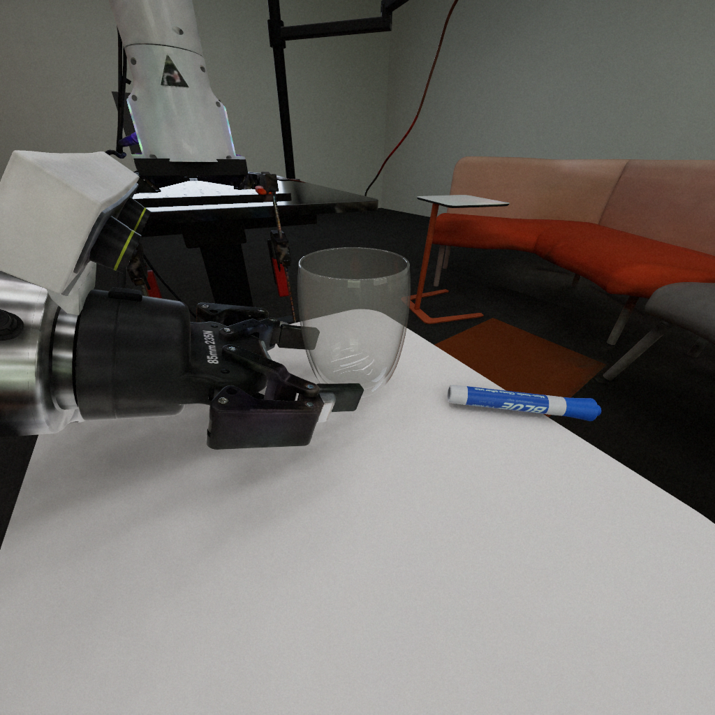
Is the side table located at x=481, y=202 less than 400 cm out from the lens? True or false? true
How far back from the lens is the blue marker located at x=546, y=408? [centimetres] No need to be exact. 24 cm
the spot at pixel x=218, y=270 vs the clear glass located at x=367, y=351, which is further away the spot at pixel x=218, y=270
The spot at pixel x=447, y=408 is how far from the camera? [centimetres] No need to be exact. 26 cm
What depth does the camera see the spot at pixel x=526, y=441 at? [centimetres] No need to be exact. 23 cm
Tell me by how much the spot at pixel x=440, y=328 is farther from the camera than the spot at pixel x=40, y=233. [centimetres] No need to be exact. 160 cm
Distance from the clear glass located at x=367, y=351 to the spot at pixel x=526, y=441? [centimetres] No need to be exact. 14 cm
